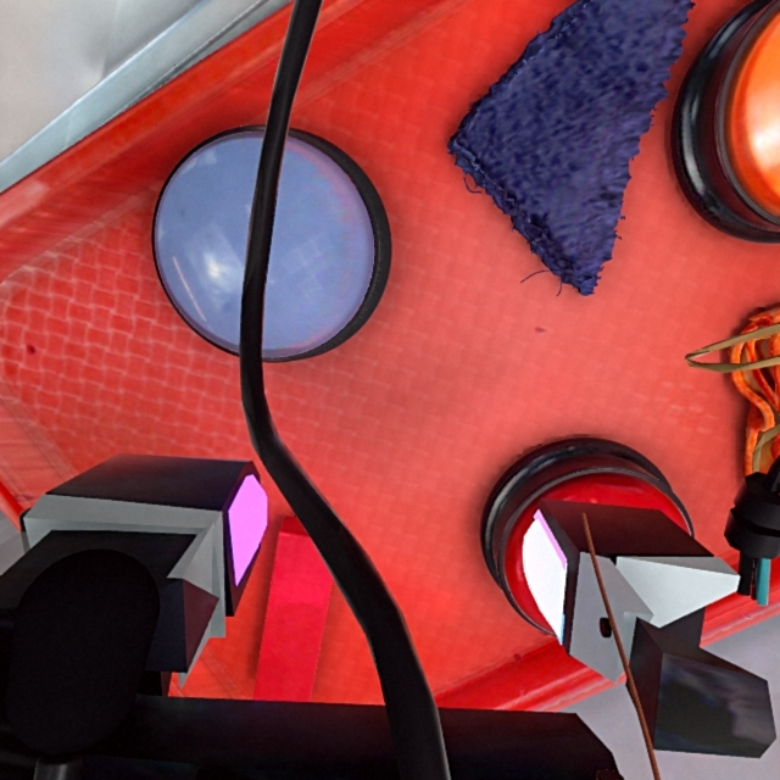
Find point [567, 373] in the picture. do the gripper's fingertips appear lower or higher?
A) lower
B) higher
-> A
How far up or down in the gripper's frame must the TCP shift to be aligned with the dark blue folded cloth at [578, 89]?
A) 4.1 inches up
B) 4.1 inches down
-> A
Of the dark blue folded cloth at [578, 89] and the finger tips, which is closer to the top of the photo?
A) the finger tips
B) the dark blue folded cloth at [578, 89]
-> B
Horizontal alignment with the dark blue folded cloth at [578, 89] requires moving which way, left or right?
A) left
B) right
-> B
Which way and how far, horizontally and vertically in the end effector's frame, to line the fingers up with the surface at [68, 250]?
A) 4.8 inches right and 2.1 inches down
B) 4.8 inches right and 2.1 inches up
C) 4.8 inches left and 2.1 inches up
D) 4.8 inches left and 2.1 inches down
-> C
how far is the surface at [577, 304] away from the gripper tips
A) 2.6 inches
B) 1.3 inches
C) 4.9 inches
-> C
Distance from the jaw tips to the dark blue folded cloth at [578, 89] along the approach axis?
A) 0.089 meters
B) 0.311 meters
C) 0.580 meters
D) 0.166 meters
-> A
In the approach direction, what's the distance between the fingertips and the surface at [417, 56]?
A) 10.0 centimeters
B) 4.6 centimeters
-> A
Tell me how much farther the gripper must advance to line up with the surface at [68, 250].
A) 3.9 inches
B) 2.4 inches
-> A
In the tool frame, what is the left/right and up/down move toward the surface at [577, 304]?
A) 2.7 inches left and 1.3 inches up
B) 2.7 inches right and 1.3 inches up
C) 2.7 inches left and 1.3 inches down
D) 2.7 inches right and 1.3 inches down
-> B
